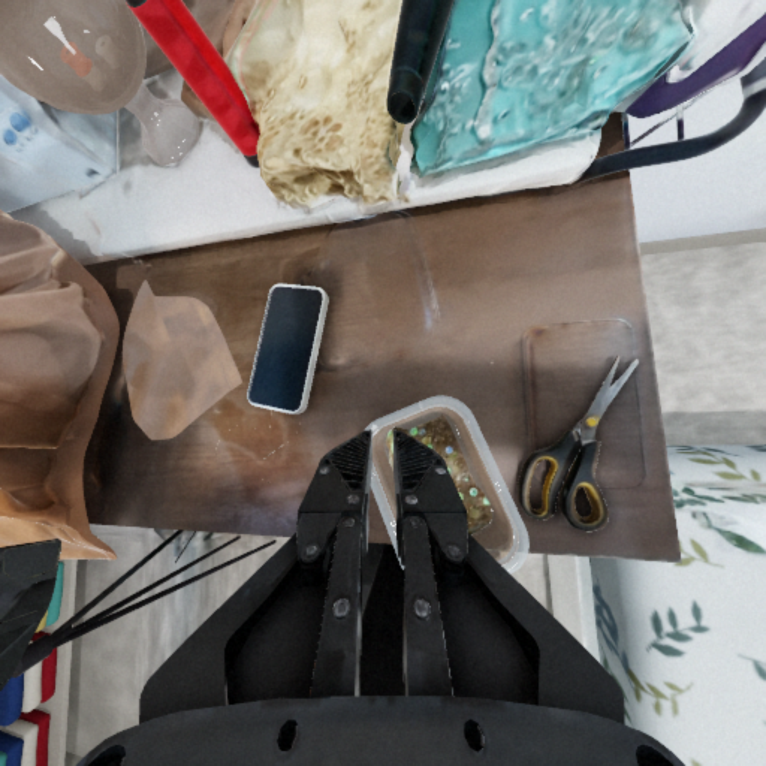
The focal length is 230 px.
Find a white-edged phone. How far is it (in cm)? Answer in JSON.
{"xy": [276, 352], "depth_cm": 29.5}
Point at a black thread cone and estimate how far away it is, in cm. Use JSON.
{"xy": [403, 99], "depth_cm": 21.0}
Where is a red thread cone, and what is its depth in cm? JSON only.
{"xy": [201, 57], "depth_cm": 19.4}
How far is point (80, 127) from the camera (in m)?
0.287
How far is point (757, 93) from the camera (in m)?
0.205
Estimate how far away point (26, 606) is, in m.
0.146
